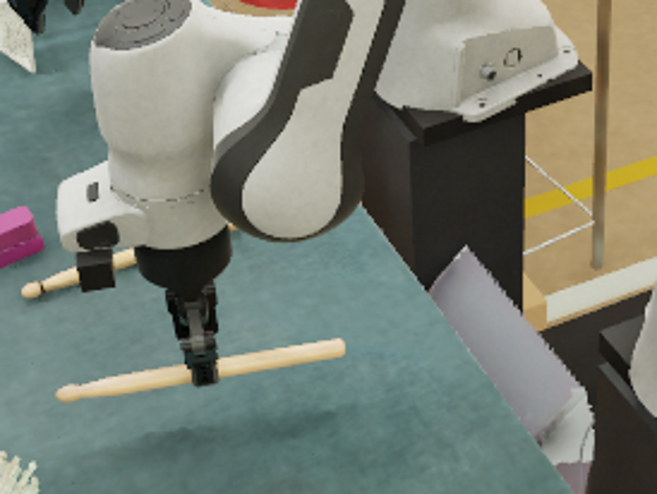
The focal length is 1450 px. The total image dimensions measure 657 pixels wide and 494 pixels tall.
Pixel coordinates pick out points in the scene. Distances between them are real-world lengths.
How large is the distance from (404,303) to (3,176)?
0.468 meters

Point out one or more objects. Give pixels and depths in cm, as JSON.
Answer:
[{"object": "drumstick", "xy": [250, 358], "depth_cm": 120.2}, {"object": "purple toy block", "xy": [1, 243], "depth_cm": 139.6}]

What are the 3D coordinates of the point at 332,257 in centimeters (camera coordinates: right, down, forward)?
(0.3, 1.0, 139.2)

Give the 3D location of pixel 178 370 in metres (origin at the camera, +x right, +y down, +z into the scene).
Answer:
(-0.123, 0.101, 1.197)

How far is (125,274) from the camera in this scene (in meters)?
1.394

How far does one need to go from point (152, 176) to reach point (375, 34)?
0.220m

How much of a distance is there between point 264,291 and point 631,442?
0.354 metres

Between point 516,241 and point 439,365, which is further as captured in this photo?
point 516,241

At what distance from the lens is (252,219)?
0.937m

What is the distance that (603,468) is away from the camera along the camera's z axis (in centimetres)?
133.6

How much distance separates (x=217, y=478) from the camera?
1202 millimetres

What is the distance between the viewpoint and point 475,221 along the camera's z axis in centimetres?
163.7

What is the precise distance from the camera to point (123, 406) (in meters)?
1.266

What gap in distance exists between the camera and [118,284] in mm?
1384

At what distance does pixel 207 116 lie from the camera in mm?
1005

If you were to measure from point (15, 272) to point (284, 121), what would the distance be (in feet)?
1.912
